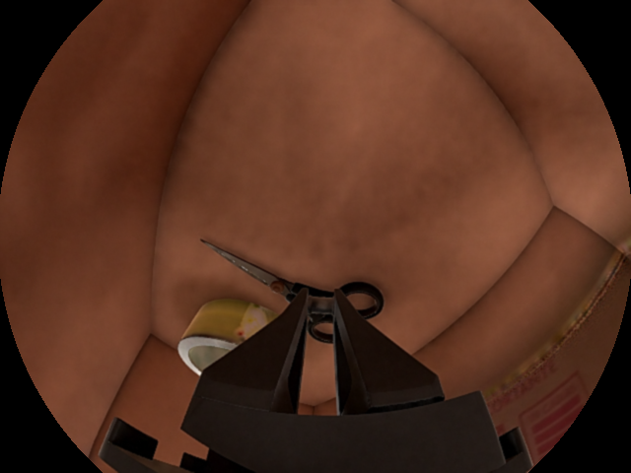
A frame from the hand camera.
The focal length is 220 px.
Question: How far is the black handled scissors located at (273, 283) from where the picture was taken? [inches] Return JSON.
Answer: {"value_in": 5.4}

Question: How far is point (496, 258) from where the picture was taken? [inches] Return JSON.
Answer: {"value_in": 5.2}

Question: How far is point (372, 162) from where the picture was taken? [inches] Return JSON.
Answer: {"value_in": 4.2}

Question: How far is point (110, 324) from where the picture was taken? [inches] Return JSON.
Answer: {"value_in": 3.9}

Question: How far is point (550, 220) from where the picture was taken? [inches] Return JSON.
Answer: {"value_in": 4.2}

Question: How far is point (498, 327) from where the picture was taken? [inches] Return JSON.
Answer: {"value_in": 4.7}

Question: depth of point (350, 242)
[inches] Return JSON.
Answer: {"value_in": 5.1}

